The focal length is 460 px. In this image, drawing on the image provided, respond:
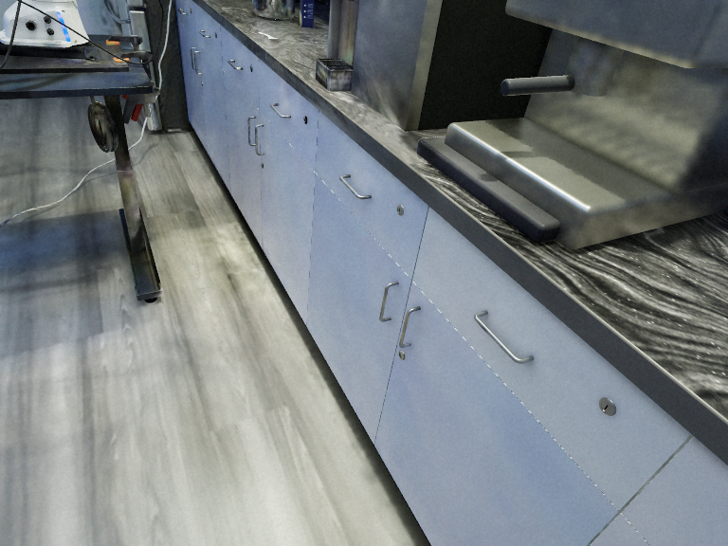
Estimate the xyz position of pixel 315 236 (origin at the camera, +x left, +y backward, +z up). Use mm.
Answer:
(140, -1319, 105)

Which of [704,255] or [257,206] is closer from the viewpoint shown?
[704,255]

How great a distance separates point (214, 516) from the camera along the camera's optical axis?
44.61 inches

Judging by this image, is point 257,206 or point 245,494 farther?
point 257,206

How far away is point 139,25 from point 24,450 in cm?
225.6

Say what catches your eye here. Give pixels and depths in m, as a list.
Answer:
- cupboard door (360, 318): 1.149 m

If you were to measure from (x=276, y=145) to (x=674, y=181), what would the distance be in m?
1.12

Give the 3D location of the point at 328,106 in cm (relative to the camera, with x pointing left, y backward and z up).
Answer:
(8.1, -104.9, 38.1)

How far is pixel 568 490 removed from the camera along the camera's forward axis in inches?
25.13

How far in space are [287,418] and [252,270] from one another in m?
0.74

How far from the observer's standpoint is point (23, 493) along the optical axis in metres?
1.12

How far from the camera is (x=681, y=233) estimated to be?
724 mm

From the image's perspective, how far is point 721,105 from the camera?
600mm

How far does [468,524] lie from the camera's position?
0.89 meters

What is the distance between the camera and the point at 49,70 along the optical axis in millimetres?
1253

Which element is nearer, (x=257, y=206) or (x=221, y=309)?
(x=221, y=309)

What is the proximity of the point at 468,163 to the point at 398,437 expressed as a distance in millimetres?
667

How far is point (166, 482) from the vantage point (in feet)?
3.89
